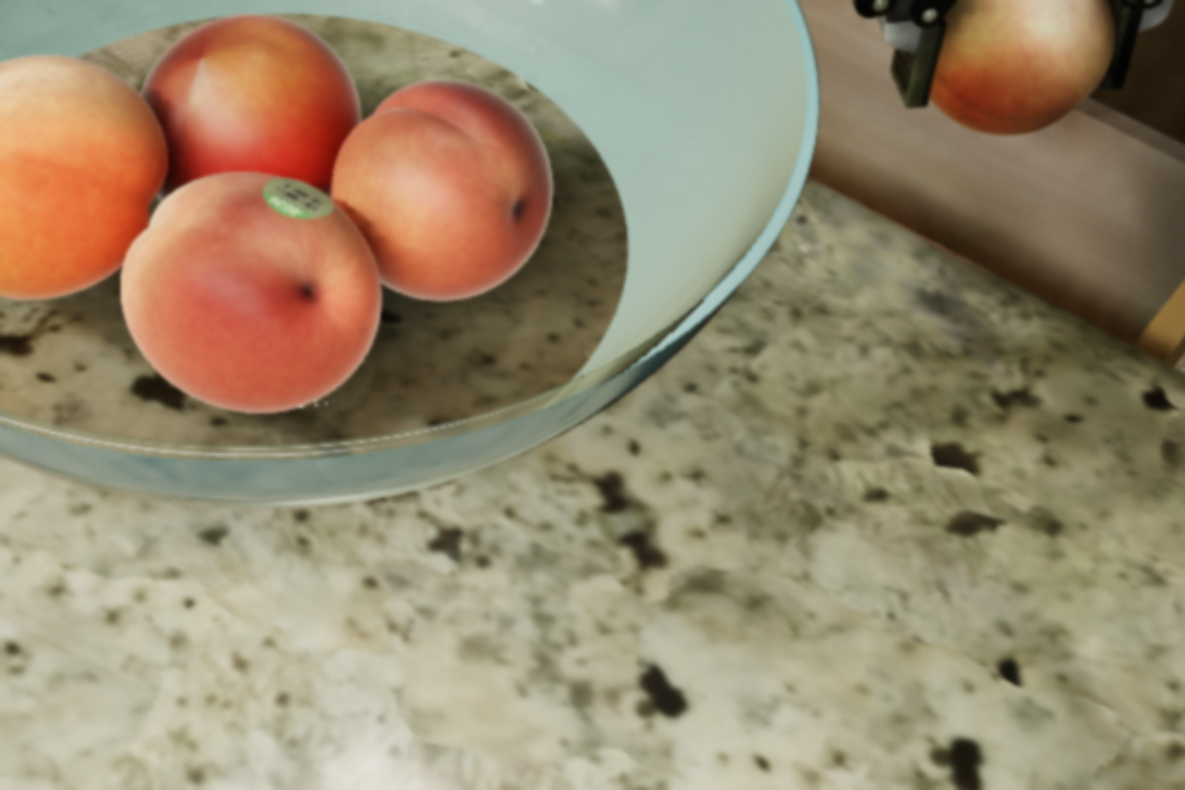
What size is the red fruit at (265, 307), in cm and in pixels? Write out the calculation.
True size ≈ 6.9 cm
Edges: (161, 203), (341, 382)
Size in the image = √((341 − 161)² + (382 − 203)²) = 254 px
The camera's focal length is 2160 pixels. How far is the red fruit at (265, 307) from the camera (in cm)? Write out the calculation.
Distance from the camera = focal length × true size / size in the image = 2160 × 6.9 / 254 = 58.7 cm
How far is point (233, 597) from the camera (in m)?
0.575
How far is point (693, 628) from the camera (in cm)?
58.4
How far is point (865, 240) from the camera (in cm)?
69.6
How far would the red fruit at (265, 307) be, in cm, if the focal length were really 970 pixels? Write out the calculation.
Distance from the camera = focal length × true size / size in the image = 970 × 6.9 / 254 = 26.4 cm
